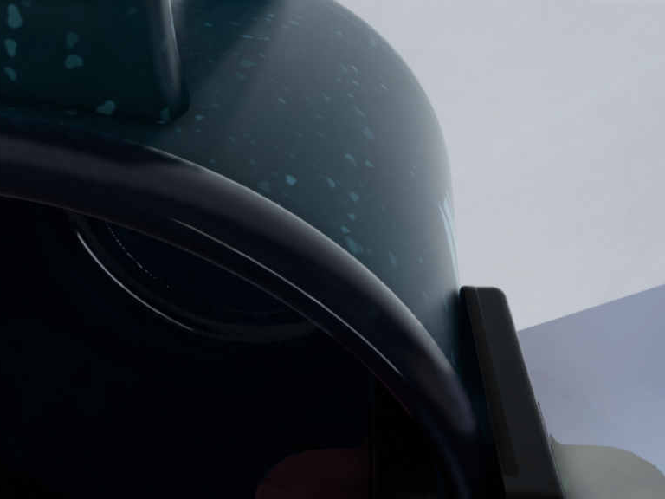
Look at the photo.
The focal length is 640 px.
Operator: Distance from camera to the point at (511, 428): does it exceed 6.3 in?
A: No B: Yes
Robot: A
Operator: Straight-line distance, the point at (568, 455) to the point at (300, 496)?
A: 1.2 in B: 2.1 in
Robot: A
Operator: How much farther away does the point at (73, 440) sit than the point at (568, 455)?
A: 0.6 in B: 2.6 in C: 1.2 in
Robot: B
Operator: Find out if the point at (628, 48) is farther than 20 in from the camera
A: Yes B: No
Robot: B
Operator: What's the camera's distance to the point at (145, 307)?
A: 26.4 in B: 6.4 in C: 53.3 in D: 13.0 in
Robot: B
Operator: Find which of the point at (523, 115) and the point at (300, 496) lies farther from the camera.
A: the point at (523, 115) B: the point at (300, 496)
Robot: A
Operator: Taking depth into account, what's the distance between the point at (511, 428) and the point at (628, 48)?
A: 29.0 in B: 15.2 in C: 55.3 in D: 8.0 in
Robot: D
